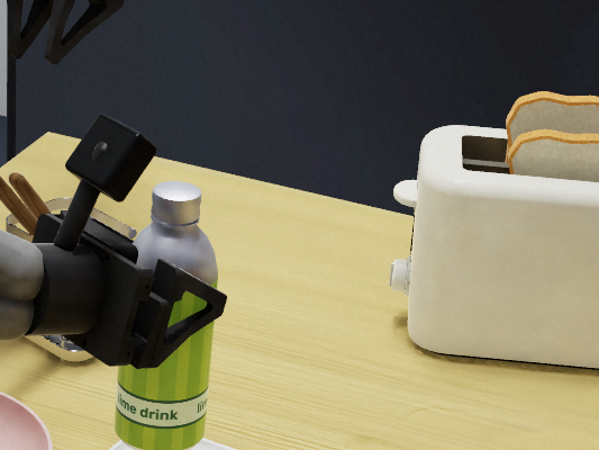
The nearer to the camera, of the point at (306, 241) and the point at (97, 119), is the point at (97, 119).
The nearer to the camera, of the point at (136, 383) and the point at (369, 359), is the point at (136, 383).
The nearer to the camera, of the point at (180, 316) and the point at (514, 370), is the point at (180, 316).
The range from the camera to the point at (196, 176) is 1.82 metres.
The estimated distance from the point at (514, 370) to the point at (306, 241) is 0.28 metres.
